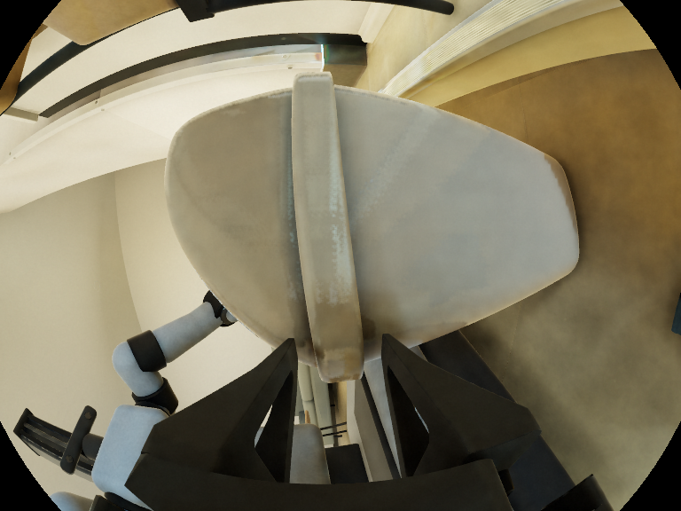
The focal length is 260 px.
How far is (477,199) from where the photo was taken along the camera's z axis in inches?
5.40

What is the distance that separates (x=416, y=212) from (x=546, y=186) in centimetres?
14.4

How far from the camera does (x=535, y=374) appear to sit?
236mm

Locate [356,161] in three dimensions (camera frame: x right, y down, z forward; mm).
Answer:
(8, -45, 119)

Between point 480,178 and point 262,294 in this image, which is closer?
point 262,294

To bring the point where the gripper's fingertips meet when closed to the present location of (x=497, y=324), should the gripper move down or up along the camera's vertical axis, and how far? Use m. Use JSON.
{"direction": "down", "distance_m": 0.057}

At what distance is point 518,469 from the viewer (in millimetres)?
141

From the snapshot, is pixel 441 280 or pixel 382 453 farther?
pixel 382 453

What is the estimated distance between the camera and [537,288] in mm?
164

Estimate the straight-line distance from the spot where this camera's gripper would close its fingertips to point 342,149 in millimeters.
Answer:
92

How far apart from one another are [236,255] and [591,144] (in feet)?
0.99

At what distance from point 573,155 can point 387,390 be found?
10.67 inches

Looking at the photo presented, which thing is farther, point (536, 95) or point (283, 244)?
point (536, 95)

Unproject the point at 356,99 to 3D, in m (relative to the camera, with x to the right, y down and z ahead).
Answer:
(0.009, -0.086, 0.126)

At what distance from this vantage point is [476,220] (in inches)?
5.33

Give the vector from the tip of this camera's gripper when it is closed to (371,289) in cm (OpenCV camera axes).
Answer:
(1.4, -2.6, 0.3)

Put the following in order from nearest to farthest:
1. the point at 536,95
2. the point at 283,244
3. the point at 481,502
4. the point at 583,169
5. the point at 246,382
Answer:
the point at 481,502
the point at 246,382
the point at 283,244
the point at 583,169
the point at 536,95

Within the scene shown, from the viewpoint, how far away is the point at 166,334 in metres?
0.44

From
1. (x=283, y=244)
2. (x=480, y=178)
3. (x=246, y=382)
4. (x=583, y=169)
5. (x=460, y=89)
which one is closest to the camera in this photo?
(x=246, y=382)

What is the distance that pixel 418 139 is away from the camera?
13.1 centimetres

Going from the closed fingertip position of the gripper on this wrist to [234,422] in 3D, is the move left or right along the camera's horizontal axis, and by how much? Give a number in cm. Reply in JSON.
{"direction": "left", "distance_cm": 2.2}

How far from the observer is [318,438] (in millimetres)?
351

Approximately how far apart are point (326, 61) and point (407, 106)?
0.48 meters

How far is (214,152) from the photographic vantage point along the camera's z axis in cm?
11.7

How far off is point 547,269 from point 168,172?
0.27 metres

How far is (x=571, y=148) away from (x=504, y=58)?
0.11 m

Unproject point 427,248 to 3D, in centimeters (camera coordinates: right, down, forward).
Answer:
(4.3, -0.3, 12.5)
